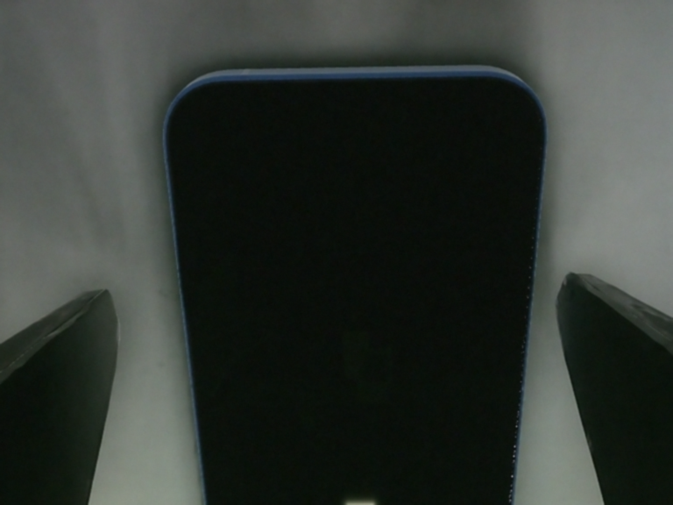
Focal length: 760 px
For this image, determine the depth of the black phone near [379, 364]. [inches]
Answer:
6.2
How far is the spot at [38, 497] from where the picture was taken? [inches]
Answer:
4.4
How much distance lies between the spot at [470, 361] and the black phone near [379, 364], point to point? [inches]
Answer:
0.7
